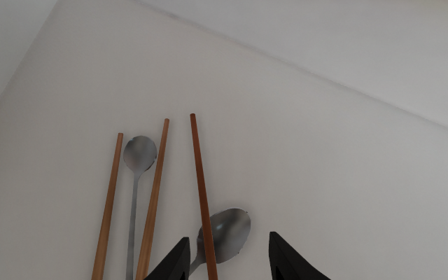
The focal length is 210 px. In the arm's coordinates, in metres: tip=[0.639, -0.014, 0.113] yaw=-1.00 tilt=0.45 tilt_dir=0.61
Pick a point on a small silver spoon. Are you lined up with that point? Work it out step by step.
Small silver spoon: at (138, 145)
Going straight down, the gripper lands at: (229, 211)
Gap right in the image ≈ -0.085 m
Gap up in the image ≈ 0.060 m
Image right, in the arm's axes = (cos(yaw), sin(yaw)) = (cos(-1.00), sin(-1.00)) = (0.540, -0.841)
Image up, in the arm's axes = (-sin(yaw), cos(yaw)) = (0.841, 0.540)
Move = gap right × image right + gap up × image up = -0.085 × (0.540, -0.841) + 0.060 × (0.841, 0.540) = (0.005, 0.104) m
Goal = tip + move = (0.639, -0.014) + (0.005, 0.104) = (0.644, 0.090) m
Length of the move = √(0.005² + 0.104²) = 0.104 m
Lined up (within 0.02 m)? 0.104 ≥ 0.02, so no
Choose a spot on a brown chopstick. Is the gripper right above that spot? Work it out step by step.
Brown chopstick: at (148, 234)
Going straight down, the gripper lands at: (229, 211)
Gap right in the image ≈ -0.069 m
Gap up in the image ≈ -0.017 m
Image right, in the arm's axes = (cos(yaw), sin(yaw)) = (cos(-1.00), sin(-1.00)) = (0.540, -0.841)
Image up, in the arm's axes = (-sin(yaw), cos(yaw)) = (0.841, 0.540)
Move = gap right × image right + gap up × image up = -0.069 × (0.540, -0.841) + (-0.017) × (0.841, 0.540) = (-0.052, 0.049) m
Goal = tip + move = (0.639, -0.014) + (-0.052, 0.049) = (0.587, 0.035) m
Length of the move = √((-0.052)² + 0.049²) = 0.071 m
Lined up (within 0.02 m)? 0.071 ≥ 0.02, so no
